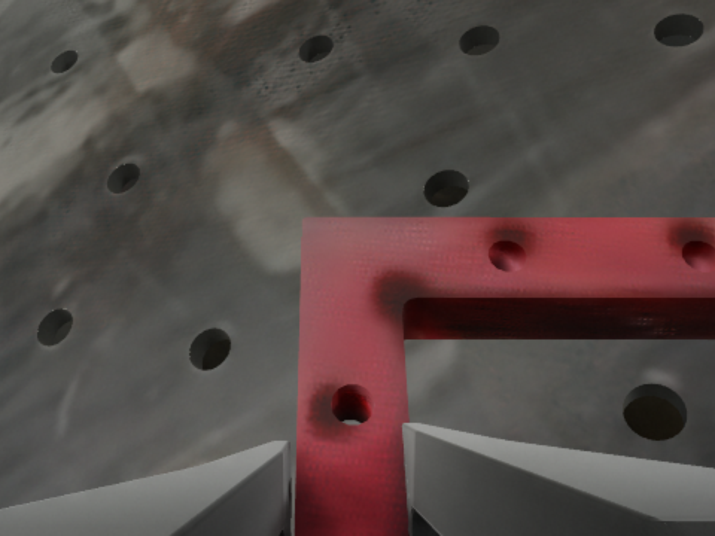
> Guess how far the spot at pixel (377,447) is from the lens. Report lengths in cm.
9.9
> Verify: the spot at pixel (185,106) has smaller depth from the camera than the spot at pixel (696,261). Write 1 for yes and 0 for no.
0
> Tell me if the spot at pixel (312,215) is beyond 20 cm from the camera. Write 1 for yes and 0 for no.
1
